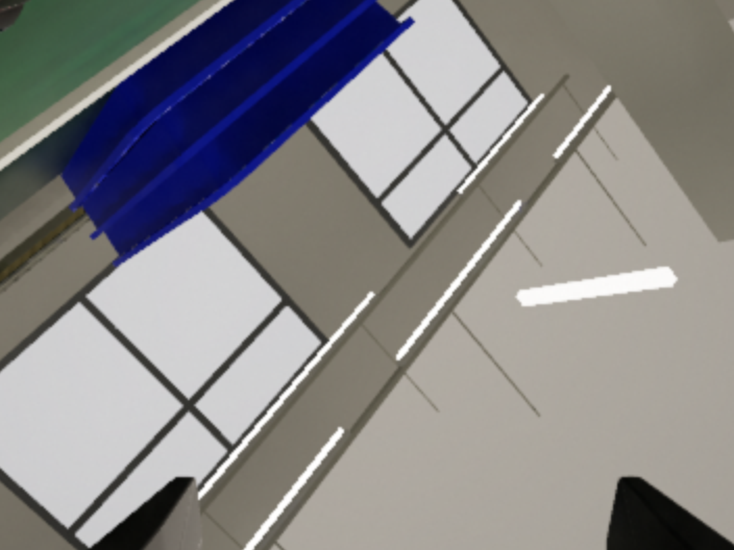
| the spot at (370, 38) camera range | 83.1 cm |
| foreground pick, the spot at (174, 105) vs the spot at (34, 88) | the spot at (34, 88) |
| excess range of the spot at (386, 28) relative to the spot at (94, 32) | 37.7 cm |
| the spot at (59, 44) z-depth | 43.3 cm |
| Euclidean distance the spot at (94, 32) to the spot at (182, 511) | 43.9 cm |
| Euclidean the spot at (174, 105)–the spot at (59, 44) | 26.4 cm |
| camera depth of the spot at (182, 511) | 10.2 cm |
